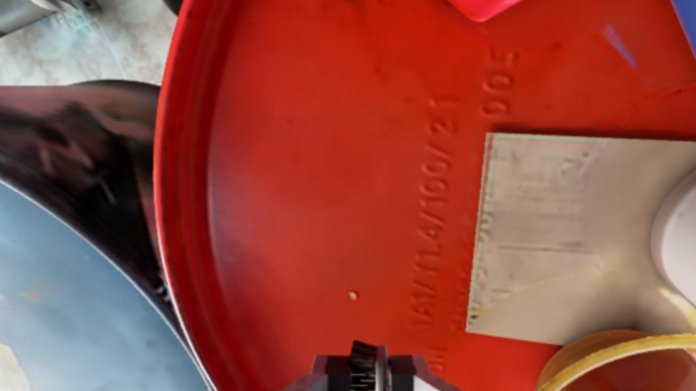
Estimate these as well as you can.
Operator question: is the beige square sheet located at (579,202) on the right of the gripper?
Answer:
yes
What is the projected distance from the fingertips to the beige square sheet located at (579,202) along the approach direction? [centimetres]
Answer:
4.4
